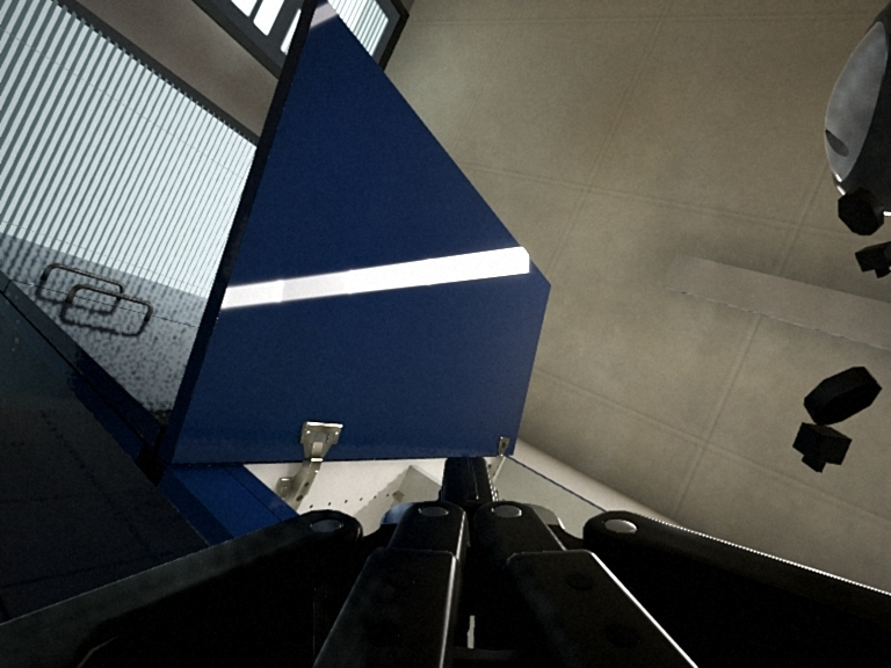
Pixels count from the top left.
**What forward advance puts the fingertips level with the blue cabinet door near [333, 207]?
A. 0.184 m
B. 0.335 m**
B.

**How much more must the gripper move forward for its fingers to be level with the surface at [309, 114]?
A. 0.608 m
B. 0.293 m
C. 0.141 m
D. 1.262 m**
B.

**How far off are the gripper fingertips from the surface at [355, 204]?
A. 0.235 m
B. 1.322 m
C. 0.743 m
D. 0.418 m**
D.

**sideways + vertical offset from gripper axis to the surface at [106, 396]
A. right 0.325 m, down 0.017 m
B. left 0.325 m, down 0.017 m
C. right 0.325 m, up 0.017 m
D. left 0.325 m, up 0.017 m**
B.

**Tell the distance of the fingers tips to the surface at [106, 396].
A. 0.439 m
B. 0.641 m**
A.

